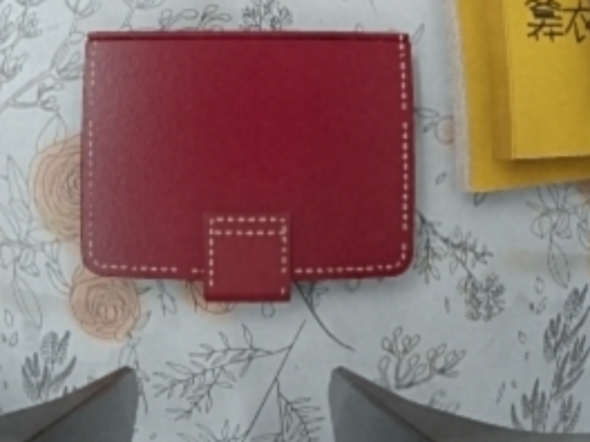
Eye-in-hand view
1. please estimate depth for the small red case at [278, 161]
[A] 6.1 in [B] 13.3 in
[A] 6.1 in
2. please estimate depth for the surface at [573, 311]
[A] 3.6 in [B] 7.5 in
[B] 7.5 in
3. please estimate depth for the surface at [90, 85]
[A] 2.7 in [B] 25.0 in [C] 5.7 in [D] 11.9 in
[C] 5.7 in
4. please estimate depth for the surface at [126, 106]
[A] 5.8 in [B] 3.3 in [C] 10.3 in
[A] 5.8 in
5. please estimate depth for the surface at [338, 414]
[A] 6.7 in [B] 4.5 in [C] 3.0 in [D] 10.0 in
[B] 4.5 in
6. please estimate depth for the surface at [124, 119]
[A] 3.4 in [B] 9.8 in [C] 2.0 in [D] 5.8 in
[D] 5.8 in
